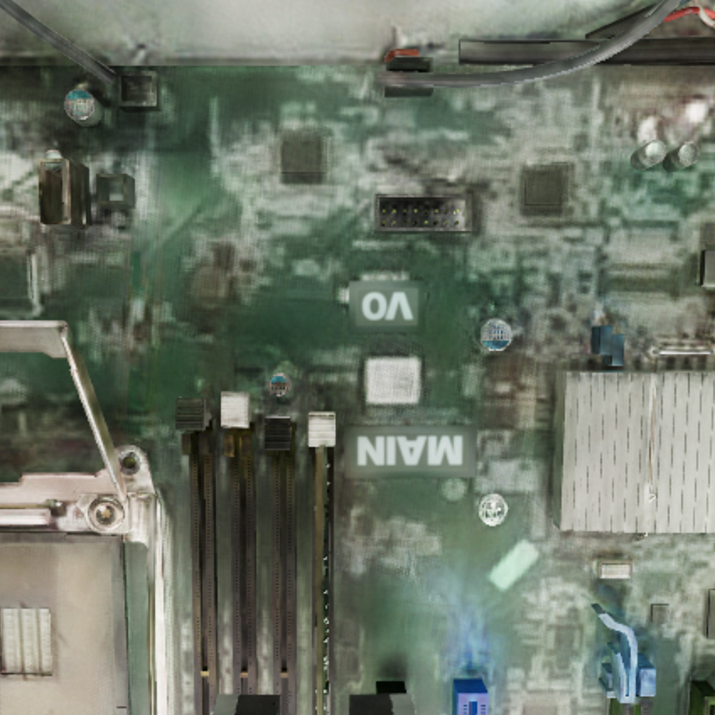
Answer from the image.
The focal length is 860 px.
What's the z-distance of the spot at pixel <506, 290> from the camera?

The depth is 0.216 m.

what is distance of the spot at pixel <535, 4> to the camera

It's about 0.224 m away.

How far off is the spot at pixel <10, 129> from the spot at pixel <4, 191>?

0.015 m or so.

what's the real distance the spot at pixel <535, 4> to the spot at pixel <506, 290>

~0.071 m

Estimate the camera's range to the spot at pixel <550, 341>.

The depth is 0.217 m.

